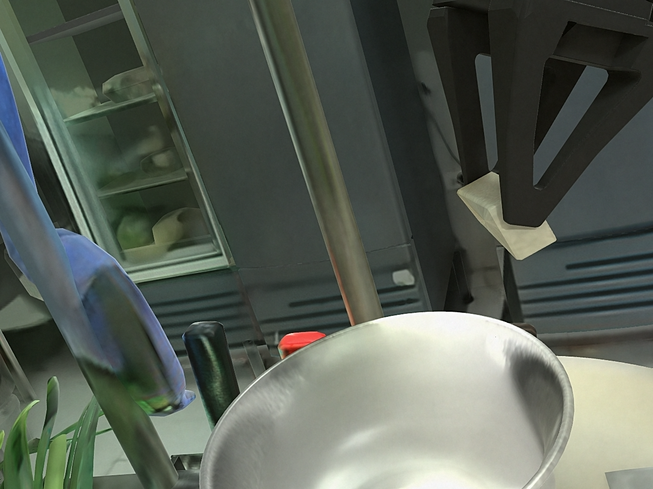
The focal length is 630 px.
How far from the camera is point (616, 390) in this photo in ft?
1.206

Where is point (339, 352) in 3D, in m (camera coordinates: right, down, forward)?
(0.008, 0.064, 0.369)

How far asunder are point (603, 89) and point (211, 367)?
1.312 ft

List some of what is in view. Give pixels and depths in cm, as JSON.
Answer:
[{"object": "green onion", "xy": [17, 469], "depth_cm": 55.5}, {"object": "black handled knife", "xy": [216, 381], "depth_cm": 53.7}]

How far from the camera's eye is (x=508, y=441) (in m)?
0.336

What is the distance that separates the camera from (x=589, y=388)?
376 mm

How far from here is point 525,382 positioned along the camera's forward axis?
0.306m

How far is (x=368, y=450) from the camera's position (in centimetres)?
37.2

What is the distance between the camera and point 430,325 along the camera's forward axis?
358 millimetres

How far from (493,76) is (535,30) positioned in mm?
24

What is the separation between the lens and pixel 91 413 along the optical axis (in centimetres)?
65.9

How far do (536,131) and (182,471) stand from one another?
0.481 meters

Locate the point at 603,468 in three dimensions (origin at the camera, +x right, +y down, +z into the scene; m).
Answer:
(0.141, 0.115, 0.320)

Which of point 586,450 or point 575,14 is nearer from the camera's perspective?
point 575,14

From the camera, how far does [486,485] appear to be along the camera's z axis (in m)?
0.331

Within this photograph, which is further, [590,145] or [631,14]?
[590,145]

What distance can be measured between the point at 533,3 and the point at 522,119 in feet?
0.124

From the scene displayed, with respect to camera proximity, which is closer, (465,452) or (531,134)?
(531,134)
